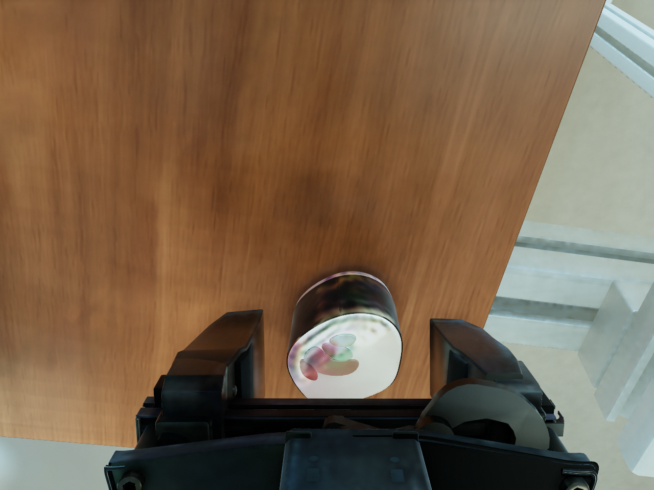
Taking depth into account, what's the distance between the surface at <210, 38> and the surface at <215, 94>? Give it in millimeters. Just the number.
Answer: 15
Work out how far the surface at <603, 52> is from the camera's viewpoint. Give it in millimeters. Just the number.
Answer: 691
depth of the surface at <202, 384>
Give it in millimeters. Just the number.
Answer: 146
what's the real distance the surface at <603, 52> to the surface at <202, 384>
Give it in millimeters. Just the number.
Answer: 675
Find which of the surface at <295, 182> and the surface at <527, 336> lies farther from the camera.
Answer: surface at <527, 336>
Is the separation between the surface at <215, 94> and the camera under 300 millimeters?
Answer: Yes
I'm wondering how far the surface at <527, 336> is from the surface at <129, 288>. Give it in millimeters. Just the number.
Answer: 152
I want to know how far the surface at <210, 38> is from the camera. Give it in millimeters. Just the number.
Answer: 173
